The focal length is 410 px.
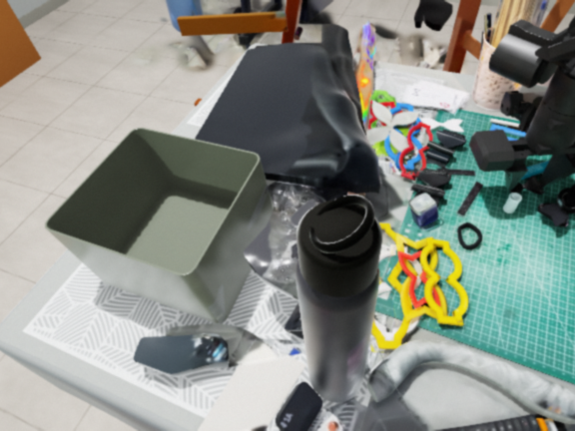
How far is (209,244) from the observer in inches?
17.83

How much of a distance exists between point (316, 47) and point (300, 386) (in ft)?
2.040

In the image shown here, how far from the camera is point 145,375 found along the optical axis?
1.640 ft

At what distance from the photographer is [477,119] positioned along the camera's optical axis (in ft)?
2.442

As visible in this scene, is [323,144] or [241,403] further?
[323,144]

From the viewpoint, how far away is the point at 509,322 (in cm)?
49.8

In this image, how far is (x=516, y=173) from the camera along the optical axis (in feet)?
1.815

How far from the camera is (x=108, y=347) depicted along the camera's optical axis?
52.7 centimetres

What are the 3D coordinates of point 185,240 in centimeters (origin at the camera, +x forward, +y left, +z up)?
(62.3, 15.6, -3.9)

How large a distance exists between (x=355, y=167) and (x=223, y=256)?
8.75 inches

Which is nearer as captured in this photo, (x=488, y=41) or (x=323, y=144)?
(x=323, y=144)

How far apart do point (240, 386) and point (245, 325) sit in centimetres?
7.7

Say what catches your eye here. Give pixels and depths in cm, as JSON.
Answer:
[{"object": "yellow bow template", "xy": [411, 314], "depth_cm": 50.7}, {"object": "white paper", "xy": [256, 383], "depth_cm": 48.0}, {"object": "thermos flask", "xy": [328, 338], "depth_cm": 32.3}, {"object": "black glitter looped bow", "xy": [436, 177], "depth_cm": 64.1}, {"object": "grey-green plastic tub", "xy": [141, 215], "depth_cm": 65.3}, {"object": "black faux leather sheet", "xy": [298, 96], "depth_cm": 68.3}]

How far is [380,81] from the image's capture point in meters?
0.849

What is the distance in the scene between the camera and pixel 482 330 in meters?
0.495

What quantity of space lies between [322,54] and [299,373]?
1.876 ft

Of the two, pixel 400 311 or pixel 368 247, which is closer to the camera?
pixel 368 247

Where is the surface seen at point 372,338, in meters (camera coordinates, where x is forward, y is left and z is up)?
(0.503, -0.106, -0.153)
